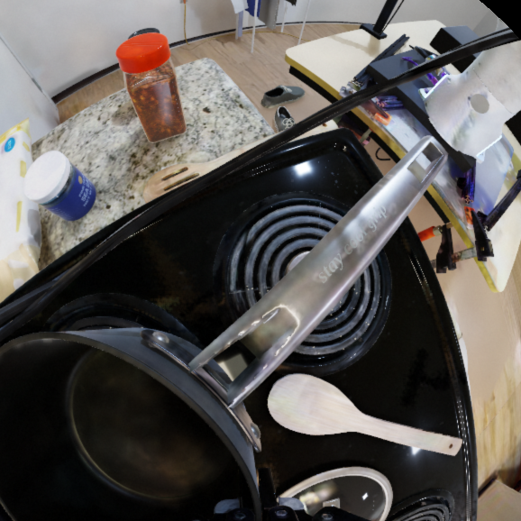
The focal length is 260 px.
fingertip distance (the stove burner coil at pixel x=250, y=260): 17.9 centimetres.
viewer distance to the spice jar at pixel x=158, y=105: 24.4 centimetres.
required fingertip move to reach the wooden spoon at pixel x=301, y=391: 5.2 centimetres to the right, then 2.4 centimetres up, then 10.5 centimetres forward.
